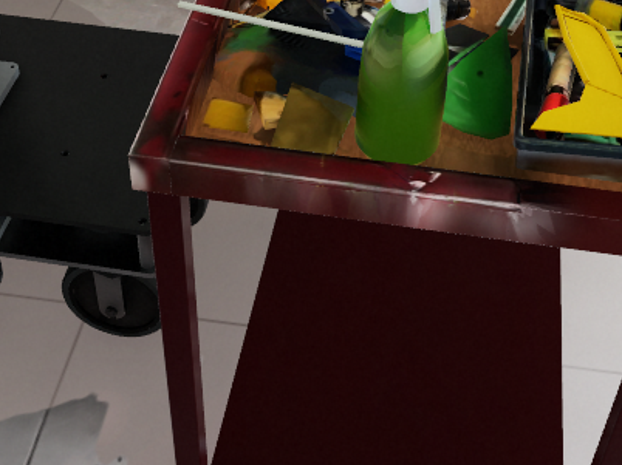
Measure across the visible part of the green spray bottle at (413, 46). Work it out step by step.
Physical size ≈ 7.0 cm
Opposite edges: (363, 43), (448, 49)
Apparent size = √((448 − 363)² + (49 − 43)²) = 85 px
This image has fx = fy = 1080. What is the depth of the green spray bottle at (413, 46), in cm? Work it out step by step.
Depth = focal length × physical size / apparent size = 1080 × 7.0 / 85 = 88.9 cm
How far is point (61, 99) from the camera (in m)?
1.744
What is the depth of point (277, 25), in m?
1.030
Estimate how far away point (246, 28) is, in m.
1.064
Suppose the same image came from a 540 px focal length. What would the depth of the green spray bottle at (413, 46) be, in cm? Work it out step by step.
Depth = focal length × physical size / apparent size = 540 × 7.0 / 85 = 44.5 cm
